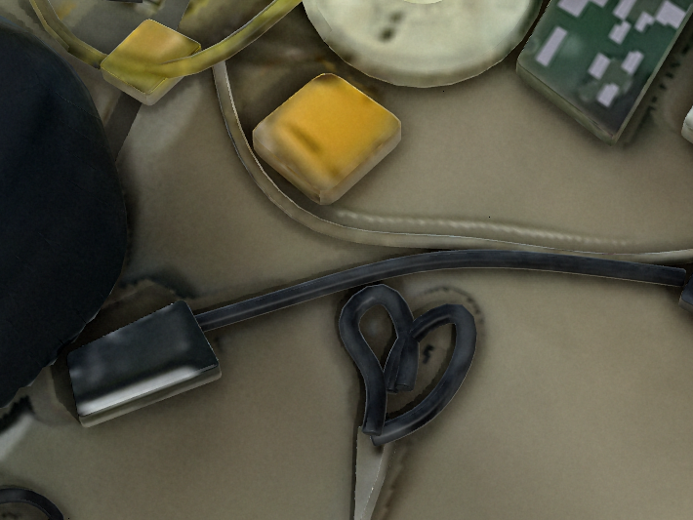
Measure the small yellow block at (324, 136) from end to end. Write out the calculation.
Actual span ≈ 5.0 cm
Opposite edges: (283, 175), (368, 97)
Apparent span = √((368 - 283)² + (175 - 97)²) = 115 px
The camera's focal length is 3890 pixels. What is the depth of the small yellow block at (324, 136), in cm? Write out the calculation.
Depth = focal length · actual span / apparent span = 3890 · 5.0 / 115 = 169.1 cm
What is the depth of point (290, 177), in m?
1.679
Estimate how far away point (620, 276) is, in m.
1.672
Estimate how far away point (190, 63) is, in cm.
168.0
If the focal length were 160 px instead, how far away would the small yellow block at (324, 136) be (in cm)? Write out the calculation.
Depth = focal length · actual span / apparent span = 160 · 5.0 / 115 = 7.0 cm
